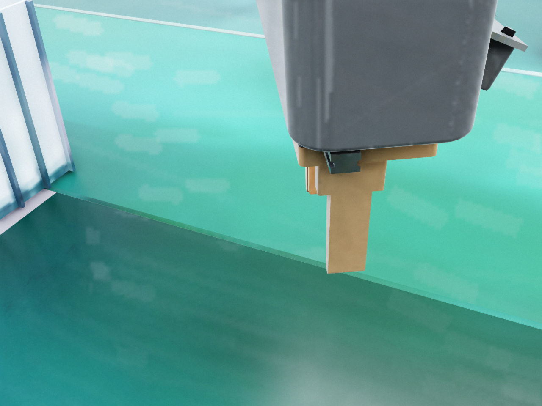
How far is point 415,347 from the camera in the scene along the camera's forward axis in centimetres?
34.4

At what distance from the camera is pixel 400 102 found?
0.13m

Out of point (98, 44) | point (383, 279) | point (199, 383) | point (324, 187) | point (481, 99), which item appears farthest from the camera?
point (98, 44)

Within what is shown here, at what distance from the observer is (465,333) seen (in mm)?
351

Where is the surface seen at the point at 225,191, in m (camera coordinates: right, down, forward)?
(-0.035, -0.009, 0.480)

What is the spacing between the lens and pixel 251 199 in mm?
470

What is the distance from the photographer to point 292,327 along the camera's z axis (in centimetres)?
36.0

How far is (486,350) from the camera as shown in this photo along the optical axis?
1.116ft

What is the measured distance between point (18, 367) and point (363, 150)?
26.5cm

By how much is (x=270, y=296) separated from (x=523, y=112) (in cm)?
33.4

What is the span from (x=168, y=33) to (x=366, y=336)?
21.77 inches

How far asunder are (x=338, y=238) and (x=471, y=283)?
0.21 metres

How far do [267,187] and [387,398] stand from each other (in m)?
0.21

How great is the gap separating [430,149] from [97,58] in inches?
24.69

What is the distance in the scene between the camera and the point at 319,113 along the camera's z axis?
0.443 feet

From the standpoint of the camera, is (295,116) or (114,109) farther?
(114,109)

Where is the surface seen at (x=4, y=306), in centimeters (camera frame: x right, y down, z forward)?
(-16.5, 6.4, 38.2)

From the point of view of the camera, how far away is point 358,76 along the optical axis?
5.11 inches

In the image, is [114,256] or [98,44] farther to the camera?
[98,44]

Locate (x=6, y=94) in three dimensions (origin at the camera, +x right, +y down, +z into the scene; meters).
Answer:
(-0.187, -0.077, 0.437)

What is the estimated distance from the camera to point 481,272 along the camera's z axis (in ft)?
1.29

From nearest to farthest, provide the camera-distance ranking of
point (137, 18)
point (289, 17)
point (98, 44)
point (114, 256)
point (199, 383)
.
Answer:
point (289, 17) → point (199, 383) → point (114, 256) → point (98, 44) → point (137, 18)

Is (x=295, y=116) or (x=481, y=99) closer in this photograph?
(x=295, y=116)
